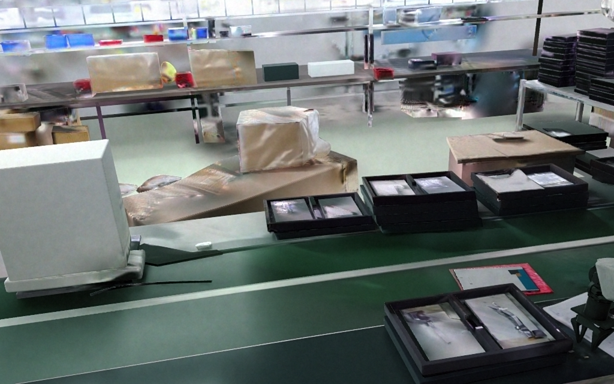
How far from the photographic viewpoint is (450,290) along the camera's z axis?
5.843 feet

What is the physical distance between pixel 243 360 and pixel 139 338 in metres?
0.361

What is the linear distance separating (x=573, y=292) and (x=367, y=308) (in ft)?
2.270

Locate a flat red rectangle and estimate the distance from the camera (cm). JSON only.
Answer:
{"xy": [542, 283], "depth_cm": 179.0}

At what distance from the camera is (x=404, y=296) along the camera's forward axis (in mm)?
1763

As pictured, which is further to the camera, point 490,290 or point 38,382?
point 490,290

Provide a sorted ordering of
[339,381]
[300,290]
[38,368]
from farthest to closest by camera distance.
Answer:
[300,290] → [38,368] → [339,381]

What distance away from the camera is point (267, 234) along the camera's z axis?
7.359 feet

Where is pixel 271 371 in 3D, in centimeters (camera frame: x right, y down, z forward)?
(-9.7, 49.7, 144.2)

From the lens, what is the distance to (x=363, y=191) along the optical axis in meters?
2.383

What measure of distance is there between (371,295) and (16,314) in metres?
1.211

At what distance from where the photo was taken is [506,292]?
5.388 feet

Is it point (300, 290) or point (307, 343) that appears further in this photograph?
point (300, 290)

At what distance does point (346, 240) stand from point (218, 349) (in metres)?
0.798

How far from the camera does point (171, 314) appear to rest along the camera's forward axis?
5.666ft

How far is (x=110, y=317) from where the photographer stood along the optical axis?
1.723m

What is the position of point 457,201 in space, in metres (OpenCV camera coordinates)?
(0.635, 0.039, 2.195)

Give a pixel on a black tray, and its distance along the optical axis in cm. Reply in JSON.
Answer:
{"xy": [438, 365], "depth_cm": 133.5}

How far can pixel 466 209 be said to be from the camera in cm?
219.1
